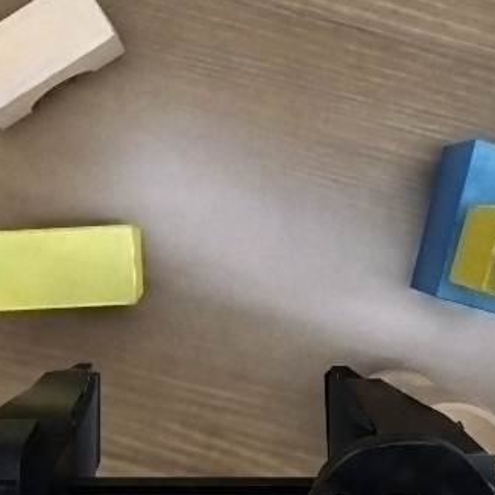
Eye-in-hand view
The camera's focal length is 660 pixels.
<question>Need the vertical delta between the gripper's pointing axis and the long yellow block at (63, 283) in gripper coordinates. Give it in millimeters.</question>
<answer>Up 15 mm</answer>
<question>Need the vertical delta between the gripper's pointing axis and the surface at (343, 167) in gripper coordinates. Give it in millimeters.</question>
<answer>Up 58 mm</answer>
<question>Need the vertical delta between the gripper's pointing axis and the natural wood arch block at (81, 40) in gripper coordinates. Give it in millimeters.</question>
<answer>Up 107 mm</answer>
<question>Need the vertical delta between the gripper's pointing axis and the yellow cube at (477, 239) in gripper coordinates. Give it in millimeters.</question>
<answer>Up 33 mm</answer>
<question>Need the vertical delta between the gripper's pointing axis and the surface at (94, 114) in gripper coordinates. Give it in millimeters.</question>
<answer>Up 81 mm</answer>
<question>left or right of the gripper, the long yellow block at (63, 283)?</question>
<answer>Left</answer>
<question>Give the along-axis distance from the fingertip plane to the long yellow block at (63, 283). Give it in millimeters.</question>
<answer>91 mm</answer>
